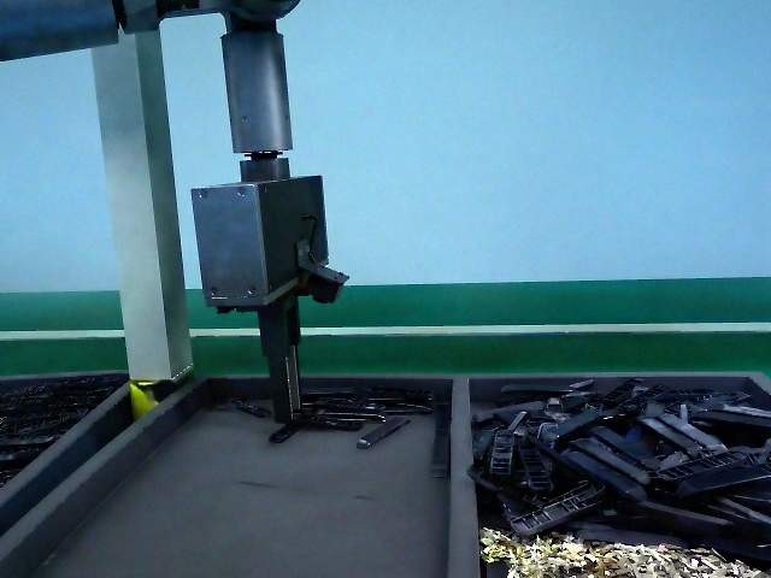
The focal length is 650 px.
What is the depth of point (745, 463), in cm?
38.3
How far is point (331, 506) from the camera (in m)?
0.40
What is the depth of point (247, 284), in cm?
41.6
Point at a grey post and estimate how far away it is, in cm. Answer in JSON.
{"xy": [137, 148], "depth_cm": 50.9}
